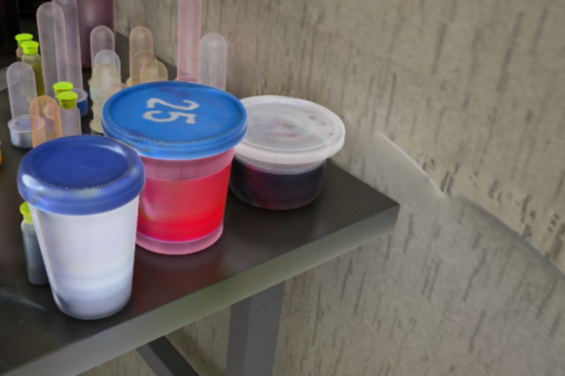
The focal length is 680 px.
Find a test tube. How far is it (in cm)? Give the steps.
Pixel: (20, 93)
Edge pixels: (20, 62), (23, 133)
Size in pixels = sqrt((23 - 20)^2 + (133 - 62)^2) = 71 px
Real size: about 6.1 cm
Depth = focal length * real size / size in pixels = 680 * 6.1 / 71 = 58.4 cm
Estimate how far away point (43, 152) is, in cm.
39.8
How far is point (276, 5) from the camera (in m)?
0.609
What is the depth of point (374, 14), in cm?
52.3
